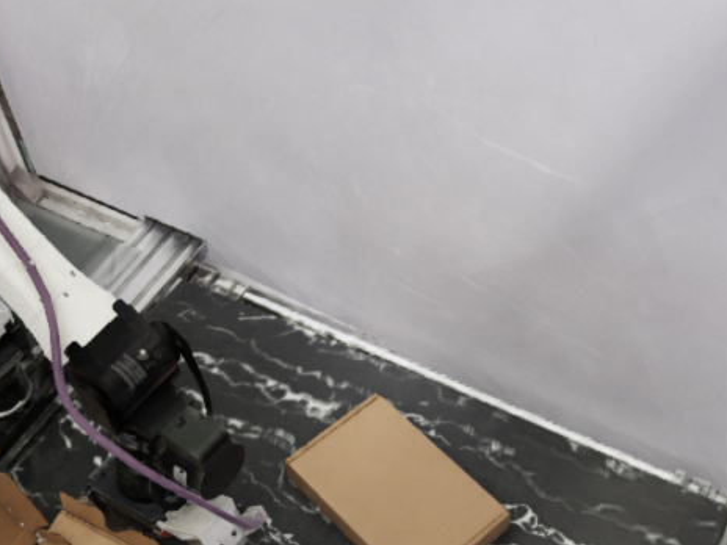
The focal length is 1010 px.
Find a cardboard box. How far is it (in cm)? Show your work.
Pixel: (430, 533)
Endpoints: (349, 539), (441, 449)
Size in pixels = sqrt((441 - 349)^2 + (539 - 449)^2) = 129 px
True size ≈ 13.7 cm
Distance = focal length * true size / size in pixels = 1010 * 13.7 / 129 = 107.3 cm
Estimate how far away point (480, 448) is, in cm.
111.0
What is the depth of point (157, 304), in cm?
124.2
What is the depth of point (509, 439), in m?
1.115
